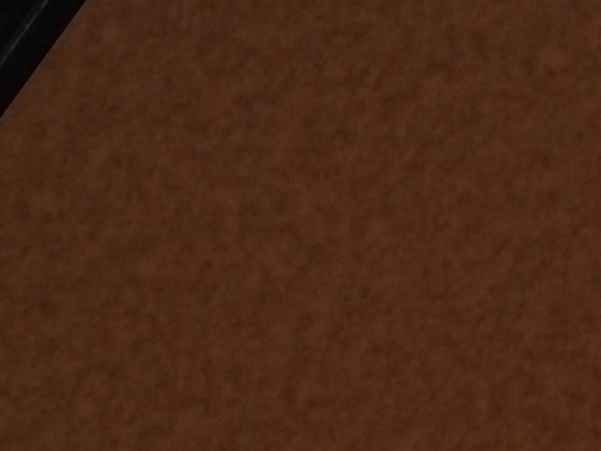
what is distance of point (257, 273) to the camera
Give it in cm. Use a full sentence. The camera sees point (257, 273) at a depth of 192 centimetres.
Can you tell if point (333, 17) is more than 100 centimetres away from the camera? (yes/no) yes
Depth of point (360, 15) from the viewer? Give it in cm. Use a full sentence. Point (360, 15) lies at roughly 190 centimetres from the camera.
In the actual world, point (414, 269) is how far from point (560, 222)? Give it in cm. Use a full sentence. A string stretched from point (414, 269) to point (560, 222) would measure 5 centimetres.
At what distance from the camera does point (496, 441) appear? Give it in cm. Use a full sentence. Point (496, 441) is at a depth of 200 centimetres.
